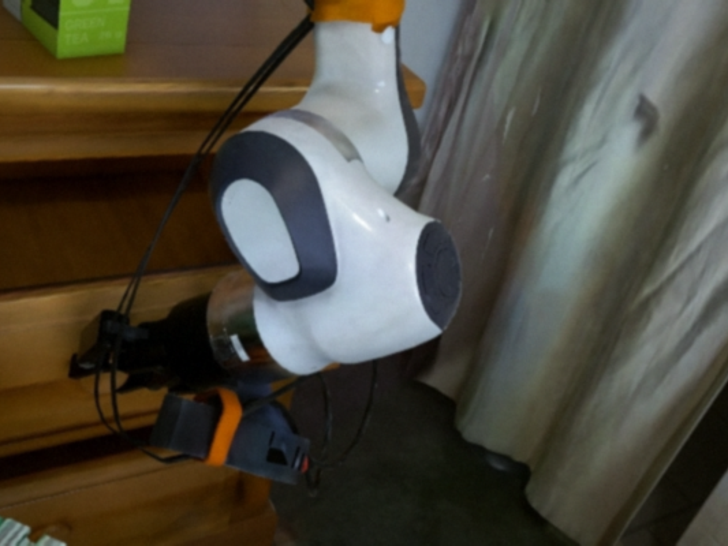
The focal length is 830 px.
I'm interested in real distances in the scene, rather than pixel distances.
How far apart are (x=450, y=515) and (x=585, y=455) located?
321mm

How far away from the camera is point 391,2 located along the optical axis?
552mm

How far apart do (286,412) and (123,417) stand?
53.4 centimetres

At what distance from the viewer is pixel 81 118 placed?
0.80 m

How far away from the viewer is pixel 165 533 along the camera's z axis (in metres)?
1.22

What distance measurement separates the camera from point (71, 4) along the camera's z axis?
0.74m

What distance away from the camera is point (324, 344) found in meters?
0.55

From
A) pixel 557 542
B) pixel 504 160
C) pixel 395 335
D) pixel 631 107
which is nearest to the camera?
pixel 395 335

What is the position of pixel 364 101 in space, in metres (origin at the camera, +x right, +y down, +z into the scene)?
(0.000, -0.120, 0.583)

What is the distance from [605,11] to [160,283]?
2.645 ft

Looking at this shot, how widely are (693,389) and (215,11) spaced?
85.0 cm

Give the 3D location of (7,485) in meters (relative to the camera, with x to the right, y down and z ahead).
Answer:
(-0.435, 0.259, 1.023)

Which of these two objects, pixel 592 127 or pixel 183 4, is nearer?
pixel 183 4

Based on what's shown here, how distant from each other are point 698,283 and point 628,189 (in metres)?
0.19

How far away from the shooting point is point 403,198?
1.81 metres

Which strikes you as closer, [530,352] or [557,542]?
[530,352]

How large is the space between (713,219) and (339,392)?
911mm

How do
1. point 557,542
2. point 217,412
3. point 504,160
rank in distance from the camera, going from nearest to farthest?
point 217,412 → point 504,160 → point 557,542

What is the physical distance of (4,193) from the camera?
101.4 cm

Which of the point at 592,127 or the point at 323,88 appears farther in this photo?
the point at 592,127

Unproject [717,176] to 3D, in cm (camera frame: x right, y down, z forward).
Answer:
(47.6, -13.0, 110.9)

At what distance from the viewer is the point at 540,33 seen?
4.324 feet

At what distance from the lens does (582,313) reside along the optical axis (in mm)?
1397
